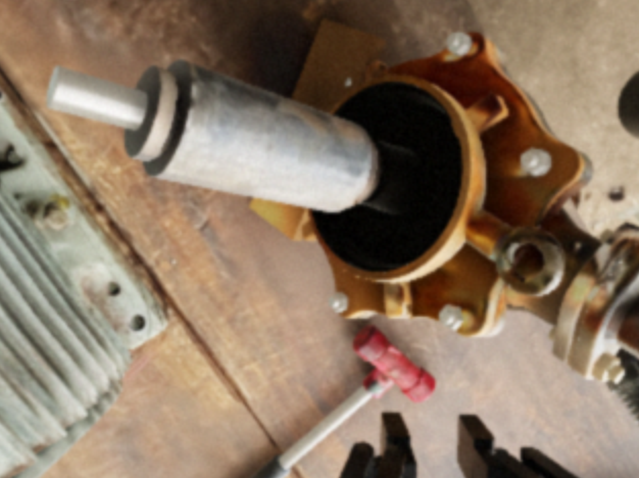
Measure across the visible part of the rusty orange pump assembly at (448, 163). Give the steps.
Real size ≈ 19.6 cm
Edge pixels: (341, 315), (510, 76)
Size in pixels = √((510 − 341)² + (315 − 76)²) = 293 px
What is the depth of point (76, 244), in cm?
43.4
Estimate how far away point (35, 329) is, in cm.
34.2
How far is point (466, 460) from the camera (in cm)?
16.7
